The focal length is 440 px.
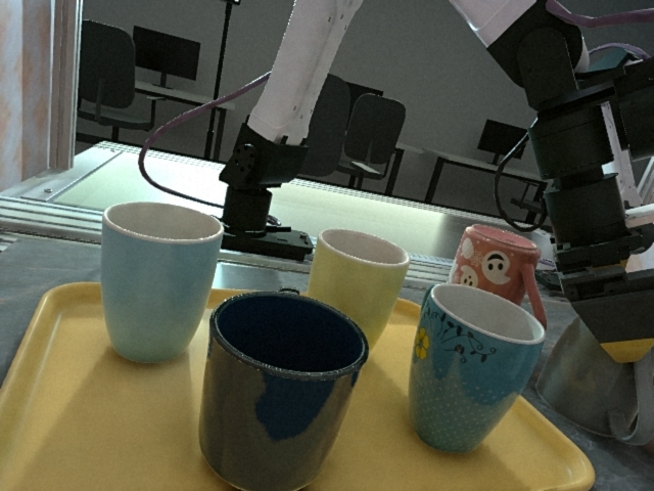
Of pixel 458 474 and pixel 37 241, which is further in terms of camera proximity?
pixel 37 241

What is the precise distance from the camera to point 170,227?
1.165ft

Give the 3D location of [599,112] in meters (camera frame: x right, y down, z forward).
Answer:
(0.220, -0.108, 0.351)

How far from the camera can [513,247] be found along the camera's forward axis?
46.7 cm

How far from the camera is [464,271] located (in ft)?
1.624

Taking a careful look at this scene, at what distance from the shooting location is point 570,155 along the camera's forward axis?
353 millimetres

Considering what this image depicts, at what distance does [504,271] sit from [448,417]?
0.754 feet

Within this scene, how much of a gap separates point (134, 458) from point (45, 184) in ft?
1.823

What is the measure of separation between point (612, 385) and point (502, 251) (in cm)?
15.9

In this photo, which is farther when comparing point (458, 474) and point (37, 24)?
point (37, 24)

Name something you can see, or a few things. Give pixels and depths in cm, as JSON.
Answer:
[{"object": "dark blue mug", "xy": [288, 357], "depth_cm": 30.0}, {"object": "light blue mug", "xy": [149, 307], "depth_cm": 29.4}, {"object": "teal blue mug", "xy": [491, 351], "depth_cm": 26.4}]

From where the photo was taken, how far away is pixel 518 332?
0.318 m

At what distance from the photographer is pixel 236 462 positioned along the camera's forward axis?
0.230 m

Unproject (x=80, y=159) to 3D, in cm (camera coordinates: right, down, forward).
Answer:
(-48.3, -16.9, 85.1)

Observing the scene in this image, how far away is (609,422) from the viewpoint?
1.200 ft

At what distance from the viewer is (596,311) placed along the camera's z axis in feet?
1.074

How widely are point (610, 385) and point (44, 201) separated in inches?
27.04

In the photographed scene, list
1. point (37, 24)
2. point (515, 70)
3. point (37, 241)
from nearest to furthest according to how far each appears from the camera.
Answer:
point (515, 70) → point (37, 241) → point (37, 24)
